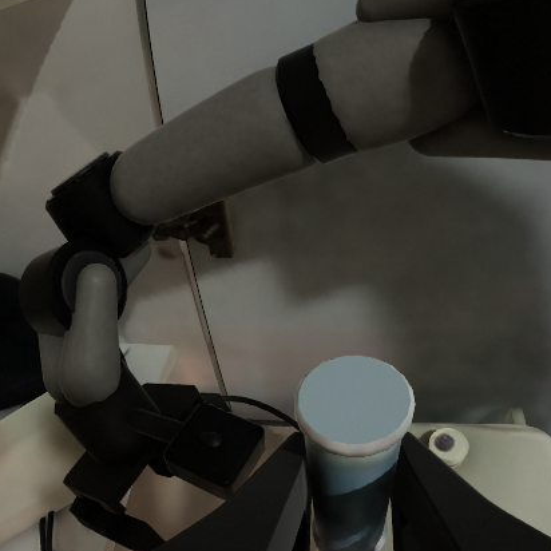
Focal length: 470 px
How far ahead of the fingertips, in the direction they point, is the black cord at (x=44, y=540)?
=> approximately 5.8 inches
The black cord at (x=44, y=540): left or right of the hand?
=> left
